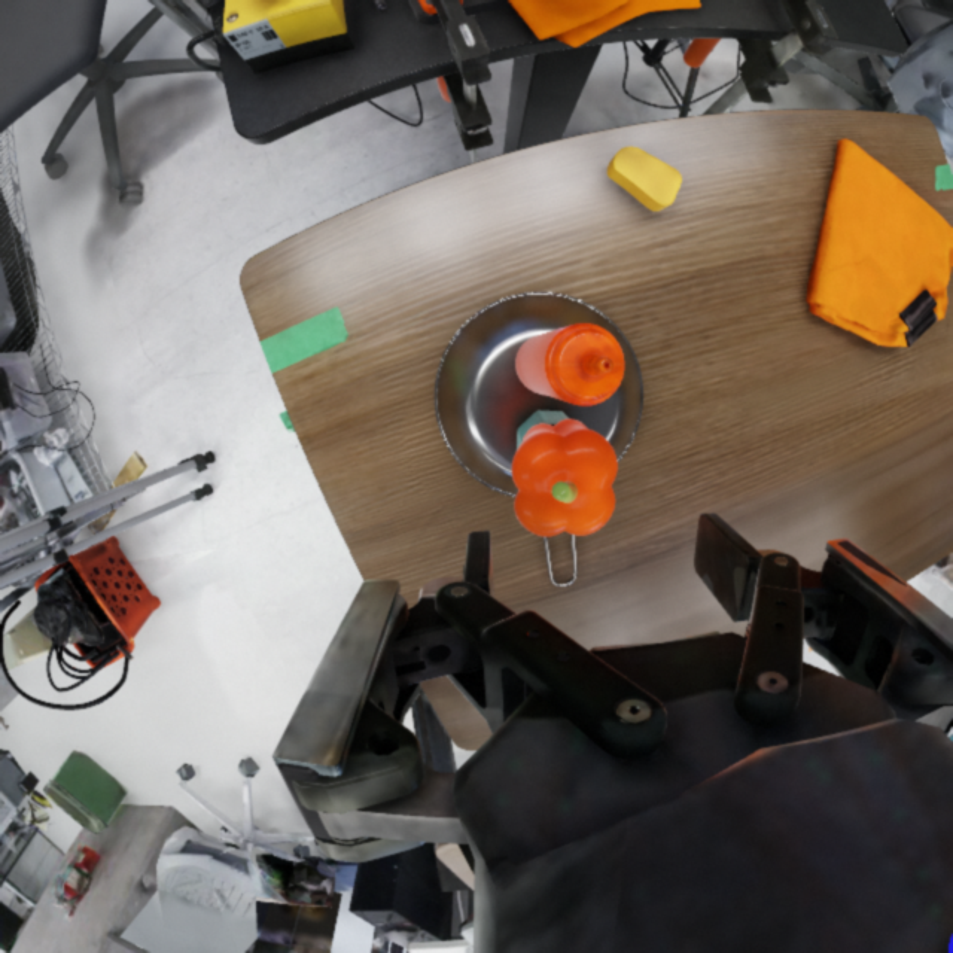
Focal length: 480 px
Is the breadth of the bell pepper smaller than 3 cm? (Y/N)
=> N
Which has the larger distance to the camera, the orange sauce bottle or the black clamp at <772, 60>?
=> The black clamp
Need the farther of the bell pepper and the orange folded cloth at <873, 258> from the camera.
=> The orange folded cloth
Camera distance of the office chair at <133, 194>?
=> 79.0 cm
